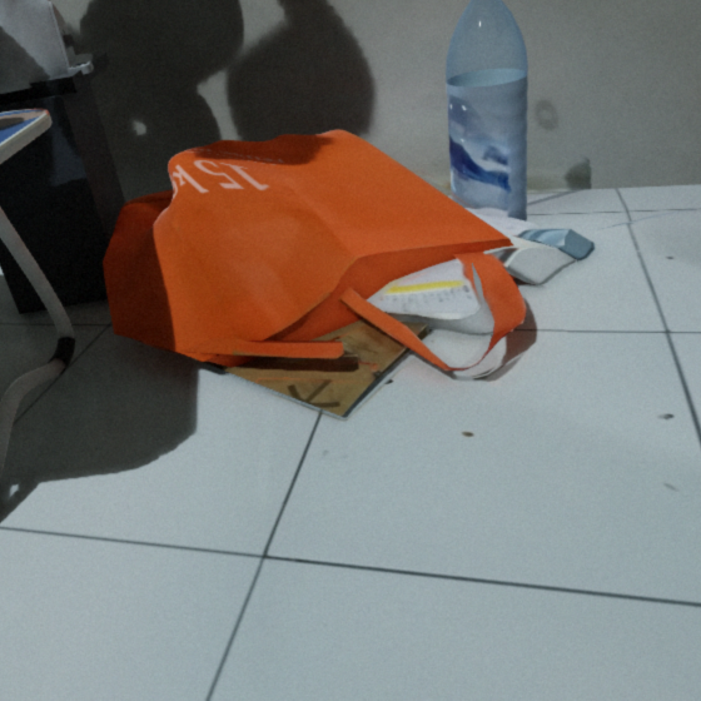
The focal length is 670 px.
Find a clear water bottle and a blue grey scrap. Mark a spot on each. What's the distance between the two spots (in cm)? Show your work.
Clear water bottle: at (485, 149), depth ≈ 78.6 cm
Blue grey scrap: at (577, 248), depth ≈ 79.0 cm
Offset across the image ≈ 16.0 cm
Depth offset = 79.0 - 78.6 = 0.4 cm
Total distance = √(offset across the image² + depth offset²) = √(16.0² + 0.4²) = 16.0 cm
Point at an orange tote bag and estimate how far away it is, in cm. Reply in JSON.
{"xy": [281, 273], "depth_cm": 70.6}
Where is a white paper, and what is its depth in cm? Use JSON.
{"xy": [462, 308], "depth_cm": 67.4}
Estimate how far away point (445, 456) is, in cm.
53.7
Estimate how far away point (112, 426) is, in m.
0.637
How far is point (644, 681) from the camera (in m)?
0.363
